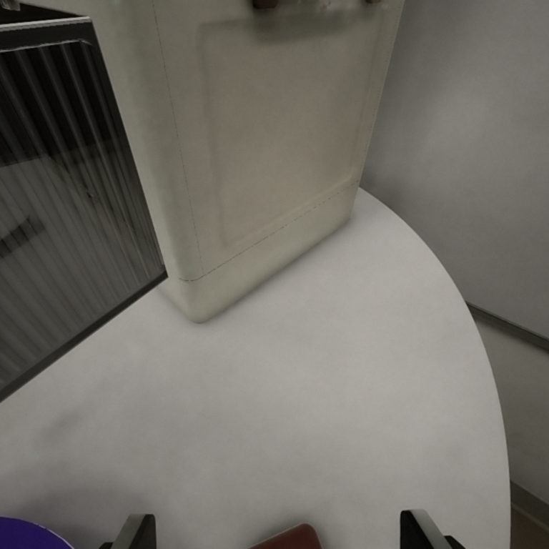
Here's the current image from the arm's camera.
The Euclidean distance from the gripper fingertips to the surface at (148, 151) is 0.205 metres.
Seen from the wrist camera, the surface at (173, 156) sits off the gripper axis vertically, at 0.157 metres up.
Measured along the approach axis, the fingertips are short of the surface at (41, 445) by 0.142 metres.
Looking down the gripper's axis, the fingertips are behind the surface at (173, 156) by 0.103 metres.
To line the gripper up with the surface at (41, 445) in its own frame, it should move 0.184 metres to the left and 0.058 metres down.
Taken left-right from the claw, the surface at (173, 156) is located 0.067 metres to the left.
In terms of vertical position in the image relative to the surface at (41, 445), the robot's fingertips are further down.
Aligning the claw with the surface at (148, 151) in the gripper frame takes 0.082 metres to the left and 0.159 metres up.
